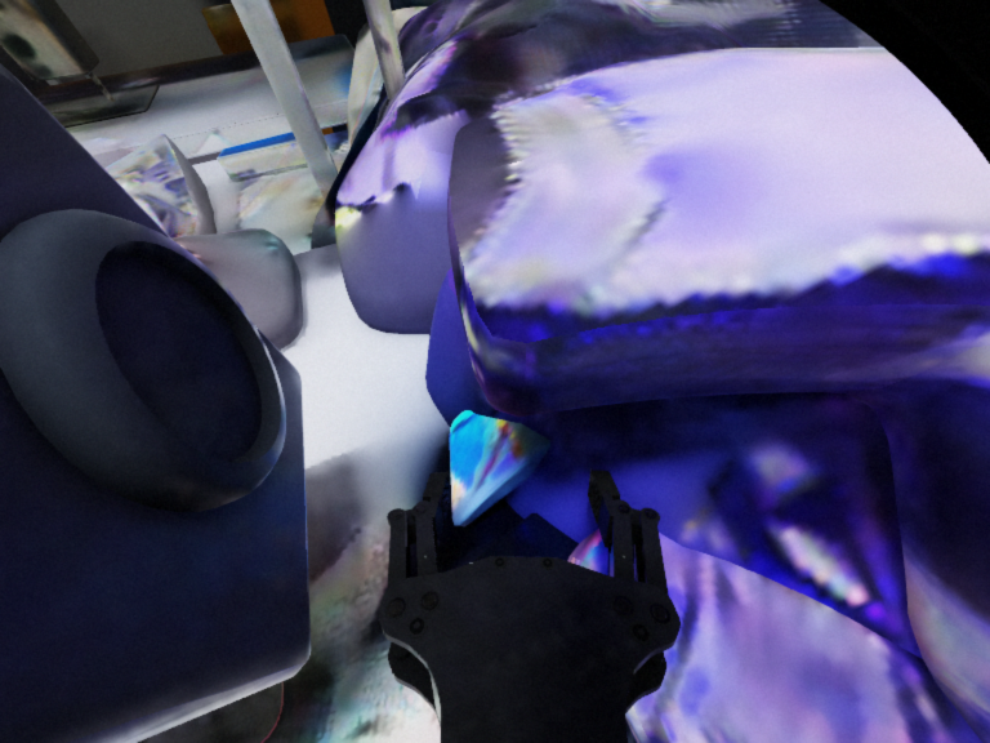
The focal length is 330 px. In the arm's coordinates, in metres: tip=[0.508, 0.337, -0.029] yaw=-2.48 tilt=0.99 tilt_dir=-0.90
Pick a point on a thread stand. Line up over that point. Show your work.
Thread stand: at (392, 80)
Spot straight below the gripper: (518, 500)
Gap right in the picture ≈ -0.094 m
Gap up in the picture ≈ 0.301 m
Picture right, in the arm's axes = (cos(yaw), sin(yaw)) = (cos(-2.48), sin(-2.48)) = (-0.789, -0.614)
Picture up, in the arm's axes = (-sin(yaw), cos(yaw)) = (0.614, -0.789)
Move = gap right * picture right + gap up * picture up = -0.094 * (-0.789, -0.614) + 0.301 * (0.614, -0.789) = (0.259, -0.180) m
Target = tip + move = (0.508, 0.337) + (0.259, -0.180) = (0.767, 0.157) m
Length of the move = sqrt(0.259^2 + (-0.180)^2) = 0.315 m
Already lined up (within 0.02 m)? 0.315 >= 0.02, so no
